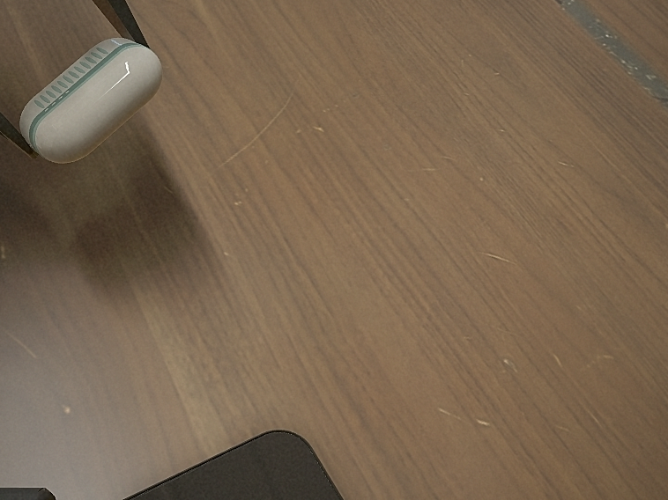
Q: What's the range from the camera to the white earbud case? Answer in a sentence.
A: Along the camera's viewing axis, the white earbud case is 32.9 centimeters out.
Q: What does the white earbud case measure lengthwise? Answer in a sentence.
A: The actual length of the white earbud case is close to 6.0 centimeters.
